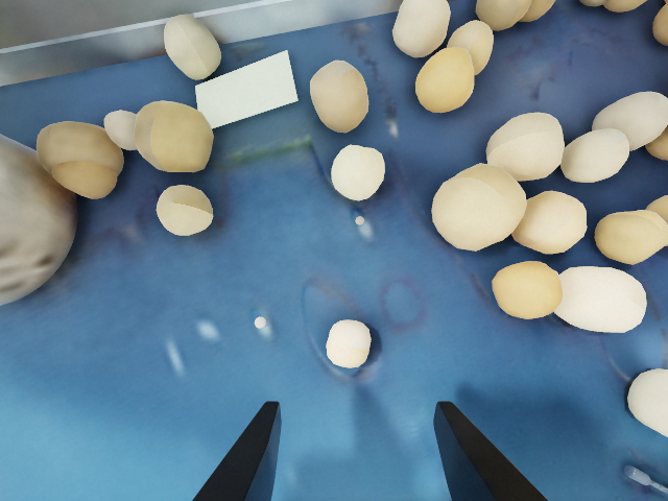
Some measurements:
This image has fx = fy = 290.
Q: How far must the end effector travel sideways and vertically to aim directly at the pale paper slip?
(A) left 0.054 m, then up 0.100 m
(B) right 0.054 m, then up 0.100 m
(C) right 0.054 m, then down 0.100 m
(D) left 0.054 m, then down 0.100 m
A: A
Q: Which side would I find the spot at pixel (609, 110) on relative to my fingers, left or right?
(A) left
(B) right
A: B
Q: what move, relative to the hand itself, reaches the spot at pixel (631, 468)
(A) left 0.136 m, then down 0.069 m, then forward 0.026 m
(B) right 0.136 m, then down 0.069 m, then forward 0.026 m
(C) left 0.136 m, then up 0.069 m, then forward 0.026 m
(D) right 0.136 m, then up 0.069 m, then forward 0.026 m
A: B
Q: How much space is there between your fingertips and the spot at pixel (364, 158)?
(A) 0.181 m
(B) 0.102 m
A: B
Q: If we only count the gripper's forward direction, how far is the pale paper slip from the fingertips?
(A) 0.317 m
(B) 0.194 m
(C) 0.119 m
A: C
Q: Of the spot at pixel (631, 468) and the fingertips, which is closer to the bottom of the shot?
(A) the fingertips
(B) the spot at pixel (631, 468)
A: B
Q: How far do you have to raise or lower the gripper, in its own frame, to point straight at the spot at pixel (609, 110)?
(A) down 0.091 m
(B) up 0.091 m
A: B
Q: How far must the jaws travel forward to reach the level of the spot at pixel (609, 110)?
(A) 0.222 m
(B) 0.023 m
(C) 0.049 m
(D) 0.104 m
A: D
